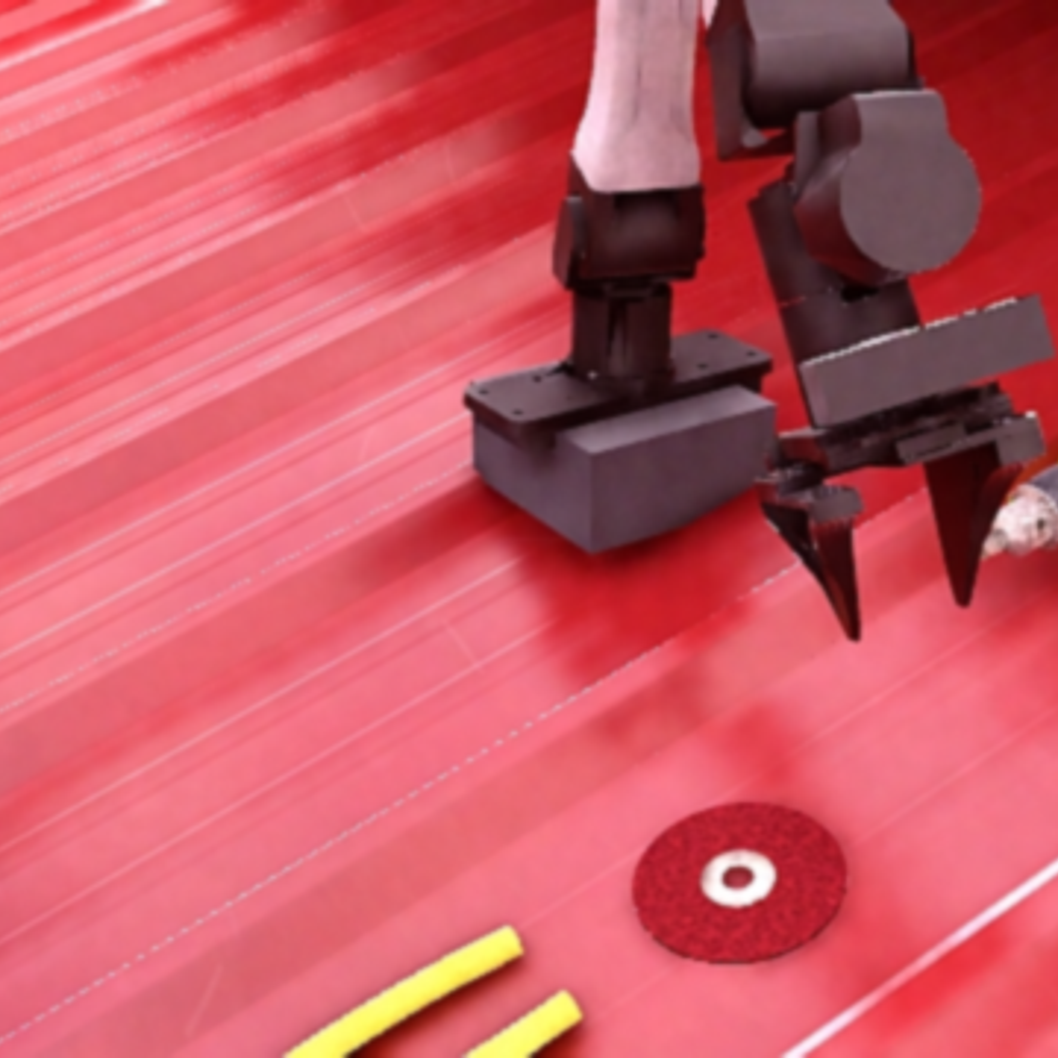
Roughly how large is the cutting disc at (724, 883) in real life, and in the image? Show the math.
Actual size ≈ 10.4 cm
Edges: (631, 883), (846, 883)
Apparent size = 846 − 631 = 215 px
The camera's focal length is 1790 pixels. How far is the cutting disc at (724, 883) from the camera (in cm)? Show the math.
Distance from the camera = focal length × actual size / apparent size = 1790 × 10.4 / 215 = 86.6 cm
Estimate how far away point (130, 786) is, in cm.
104.1
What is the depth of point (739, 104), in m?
0.75
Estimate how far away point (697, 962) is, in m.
0.83
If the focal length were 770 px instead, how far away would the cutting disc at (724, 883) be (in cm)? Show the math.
Distance from the camera = focal length × actual size / apparent size = 770 × 10.4 / 215 = 37.2 cm
